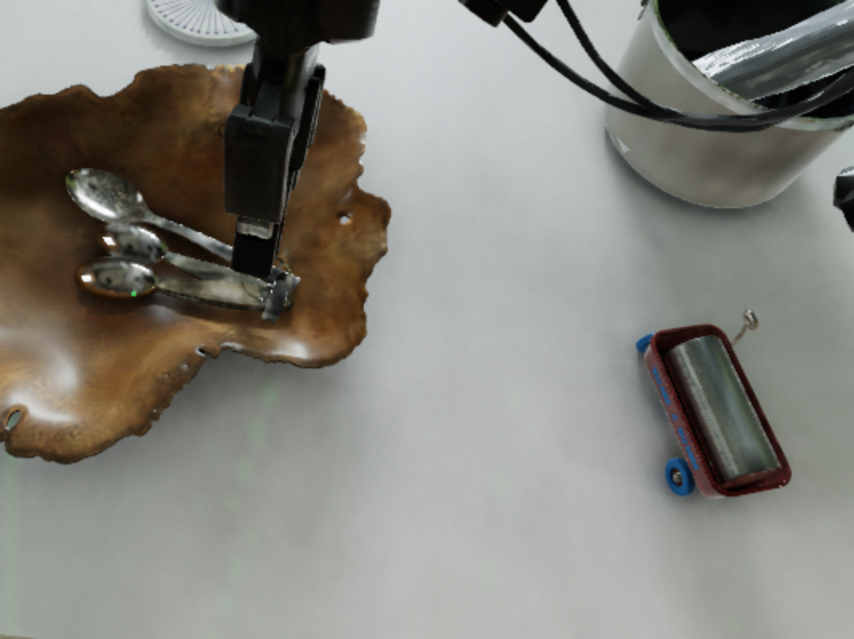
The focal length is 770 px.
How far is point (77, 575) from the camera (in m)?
0.390
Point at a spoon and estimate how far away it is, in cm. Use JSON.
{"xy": [100, 188], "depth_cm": 48.0}
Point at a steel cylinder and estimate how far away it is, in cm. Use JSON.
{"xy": [702, 369], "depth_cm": 43.3}
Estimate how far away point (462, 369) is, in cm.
47.4
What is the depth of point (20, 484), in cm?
40.8
